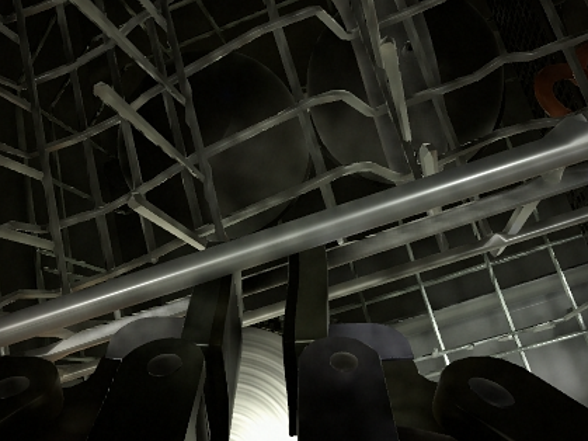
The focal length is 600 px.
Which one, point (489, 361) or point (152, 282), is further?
point (152, 282)

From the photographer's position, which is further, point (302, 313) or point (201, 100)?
point (201, 100)

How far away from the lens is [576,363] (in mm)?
581

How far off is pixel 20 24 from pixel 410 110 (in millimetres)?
209

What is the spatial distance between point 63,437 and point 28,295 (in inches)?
8.20

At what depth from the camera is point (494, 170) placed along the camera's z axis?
0.095 m

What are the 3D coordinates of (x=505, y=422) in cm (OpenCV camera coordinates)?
(2.6, 2.5, 7.3)

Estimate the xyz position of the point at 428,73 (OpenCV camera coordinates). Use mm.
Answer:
(60, -65, 265)

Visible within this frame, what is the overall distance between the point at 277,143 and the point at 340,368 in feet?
1.589

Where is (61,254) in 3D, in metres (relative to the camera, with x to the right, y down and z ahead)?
(-0.110, 0.016, 0.281)

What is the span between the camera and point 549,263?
64.0 cm

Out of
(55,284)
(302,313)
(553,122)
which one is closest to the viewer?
(302,313)

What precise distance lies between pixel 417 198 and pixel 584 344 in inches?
22.29

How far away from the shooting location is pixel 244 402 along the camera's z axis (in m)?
0.422

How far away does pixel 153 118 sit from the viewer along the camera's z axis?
1.823ft

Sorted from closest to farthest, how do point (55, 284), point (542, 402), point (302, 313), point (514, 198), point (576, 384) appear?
point (542, 402)
point (302, 313)
point (514, 198)
point (55, 284)
point (576, 384)

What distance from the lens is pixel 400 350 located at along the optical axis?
0.311 feet

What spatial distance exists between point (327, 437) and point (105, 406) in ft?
0.095

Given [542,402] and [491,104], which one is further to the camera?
[491,104]

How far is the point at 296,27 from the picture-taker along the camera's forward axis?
2.562 ft

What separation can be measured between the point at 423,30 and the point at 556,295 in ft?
1.317

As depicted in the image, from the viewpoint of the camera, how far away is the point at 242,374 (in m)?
0.427

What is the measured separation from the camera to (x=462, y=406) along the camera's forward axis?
0.245ft
